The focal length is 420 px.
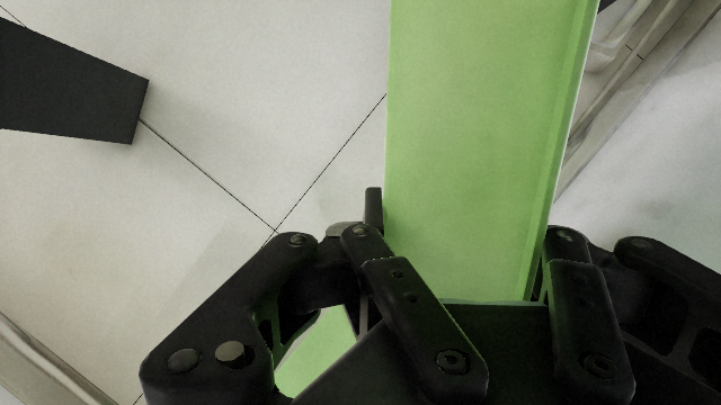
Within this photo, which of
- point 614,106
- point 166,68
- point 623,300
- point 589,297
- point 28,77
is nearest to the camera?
point 589,297

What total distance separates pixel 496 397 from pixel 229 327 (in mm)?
53

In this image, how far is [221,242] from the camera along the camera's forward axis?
719 mm

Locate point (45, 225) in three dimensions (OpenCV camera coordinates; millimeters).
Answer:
(-545, 40, 726)

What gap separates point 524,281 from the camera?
0.130 metres

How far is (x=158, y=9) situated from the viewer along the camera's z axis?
27.39 inches

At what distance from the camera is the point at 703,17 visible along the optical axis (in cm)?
59.3

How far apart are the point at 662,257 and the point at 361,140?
0.607 m

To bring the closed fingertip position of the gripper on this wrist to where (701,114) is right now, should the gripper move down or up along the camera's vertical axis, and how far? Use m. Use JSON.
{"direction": "up", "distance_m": 0.095}

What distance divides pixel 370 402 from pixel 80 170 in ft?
2.658

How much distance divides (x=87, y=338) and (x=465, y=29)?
0.855m

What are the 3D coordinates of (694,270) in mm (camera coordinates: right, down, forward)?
(83, 17, 104)

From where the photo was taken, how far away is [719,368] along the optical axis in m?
0.101

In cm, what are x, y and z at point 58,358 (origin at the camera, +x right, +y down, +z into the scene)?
(-53.1, 27.4, 73.7)

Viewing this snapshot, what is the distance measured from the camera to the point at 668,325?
0.375ft

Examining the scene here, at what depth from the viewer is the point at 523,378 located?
76 millimetres

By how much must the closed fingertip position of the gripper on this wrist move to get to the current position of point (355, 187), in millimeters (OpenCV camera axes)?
(-40, -28, 535)

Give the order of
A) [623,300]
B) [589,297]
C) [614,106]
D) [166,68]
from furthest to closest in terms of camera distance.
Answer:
1. [166,68]
2. [614,106]
3. [623,300]
4. [589,297]

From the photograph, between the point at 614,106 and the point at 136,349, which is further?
the point at 136,349

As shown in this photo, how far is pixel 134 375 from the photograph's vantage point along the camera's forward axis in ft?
2.427

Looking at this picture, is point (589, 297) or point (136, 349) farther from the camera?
point (136, 349)

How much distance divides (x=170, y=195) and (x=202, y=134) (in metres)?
0.117

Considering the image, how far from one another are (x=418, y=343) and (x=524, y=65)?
7.7 cm

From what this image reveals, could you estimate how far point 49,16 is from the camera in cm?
70.2

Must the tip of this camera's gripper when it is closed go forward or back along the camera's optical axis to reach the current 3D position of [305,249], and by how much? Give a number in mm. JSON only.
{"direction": "back", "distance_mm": 56}

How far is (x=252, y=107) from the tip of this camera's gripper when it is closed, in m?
0.594

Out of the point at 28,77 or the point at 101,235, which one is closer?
the point at 28,77
